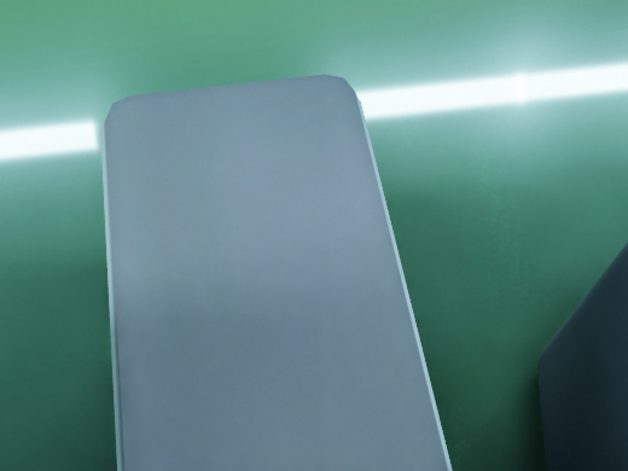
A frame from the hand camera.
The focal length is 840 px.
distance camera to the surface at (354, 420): 7.1 cm
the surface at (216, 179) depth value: 8.2 cm
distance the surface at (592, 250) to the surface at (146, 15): 9.5 cm
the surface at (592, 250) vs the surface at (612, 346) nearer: the surface at (612, 346)
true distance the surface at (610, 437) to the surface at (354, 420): 4.3 cm
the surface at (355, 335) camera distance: 7.4 cm
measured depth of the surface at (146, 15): 16.6 cm
